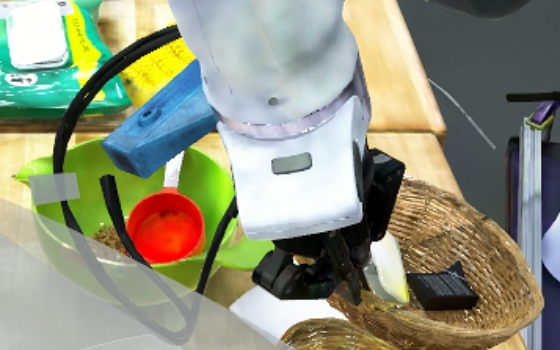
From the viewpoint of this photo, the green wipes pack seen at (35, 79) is 47.0 inches away.
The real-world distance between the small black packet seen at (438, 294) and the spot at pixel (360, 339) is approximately 4.4 inches.
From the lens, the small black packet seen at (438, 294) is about 32.5 inches away.
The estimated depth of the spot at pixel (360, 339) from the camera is 35.8 inches.
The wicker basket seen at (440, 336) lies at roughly 29.2 inches from the camera.
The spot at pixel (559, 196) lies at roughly 58.4 inches from the camera.
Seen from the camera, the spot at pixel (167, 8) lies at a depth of 56.0 inches.
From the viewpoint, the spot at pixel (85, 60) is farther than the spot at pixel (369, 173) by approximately 22.9 inches.
